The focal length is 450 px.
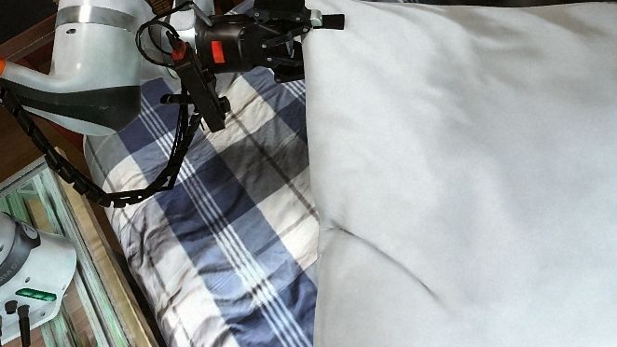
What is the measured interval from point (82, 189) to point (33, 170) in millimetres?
623

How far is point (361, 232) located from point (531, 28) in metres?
0.30

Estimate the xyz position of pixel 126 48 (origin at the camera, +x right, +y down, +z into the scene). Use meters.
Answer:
(-0.201, -0.140, 0.466)

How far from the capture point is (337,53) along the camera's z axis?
0.49 meters

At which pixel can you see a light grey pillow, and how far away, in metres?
(546, 179), 0.430 metres

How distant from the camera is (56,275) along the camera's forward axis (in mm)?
758

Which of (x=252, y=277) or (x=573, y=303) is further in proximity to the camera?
(x=252, y=277)

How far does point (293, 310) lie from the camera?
78.5cm

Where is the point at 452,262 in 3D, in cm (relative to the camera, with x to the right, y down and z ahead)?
(12.4, 7.4, 41.2)

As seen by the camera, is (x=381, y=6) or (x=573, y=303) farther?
(x=381, y=6)

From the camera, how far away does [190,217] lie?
880 mm

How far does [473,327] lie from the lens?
40.0 cm

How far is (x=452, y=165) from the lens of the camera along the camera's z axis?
0.44 meters

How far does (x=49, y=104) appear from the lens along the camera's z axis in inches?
16.69

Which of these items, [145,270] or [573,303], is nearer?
[573,303]

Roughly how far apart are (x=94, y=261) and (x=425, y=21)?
0.71 meters

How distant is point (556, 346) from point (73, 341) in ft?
2.28

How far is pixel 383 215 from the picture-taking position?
43.6cm
